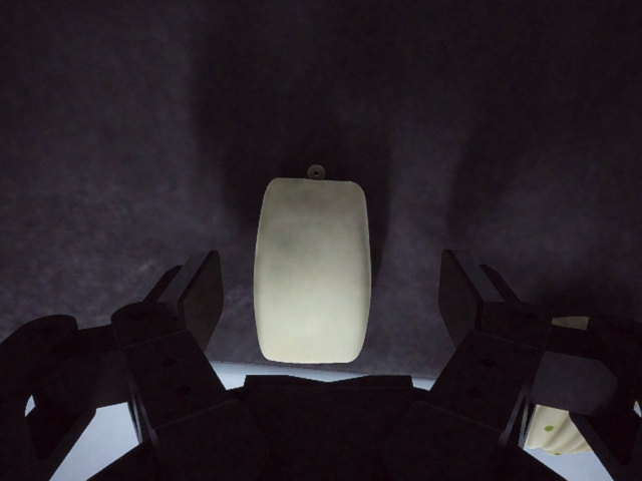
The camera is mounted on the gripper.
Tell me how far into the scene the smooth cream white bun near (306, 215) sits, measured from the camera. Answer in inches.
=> 5.6 in.
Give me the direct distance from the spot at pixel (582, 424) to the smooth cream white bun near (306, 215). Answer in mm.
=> 86 mm.
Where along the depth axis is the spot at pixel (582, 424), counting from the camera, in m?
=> 0.104 m.
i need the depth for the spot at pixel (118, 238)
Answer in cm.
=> 18.1 cm.
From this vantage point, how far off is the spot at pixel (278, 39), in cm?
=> 15.6 cm.
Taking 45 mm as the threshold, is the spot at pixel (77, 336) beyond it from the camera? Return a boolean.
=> True
